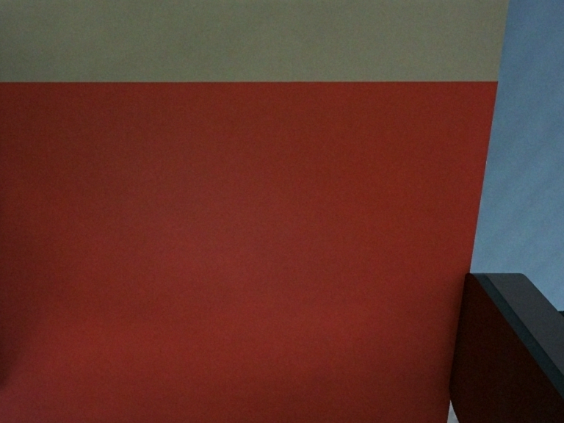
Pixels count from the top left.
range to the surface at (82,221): 66mm
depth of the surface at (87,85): 60mm
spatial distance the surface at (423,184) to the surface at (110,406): 56mm
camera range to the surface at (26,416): 78mm
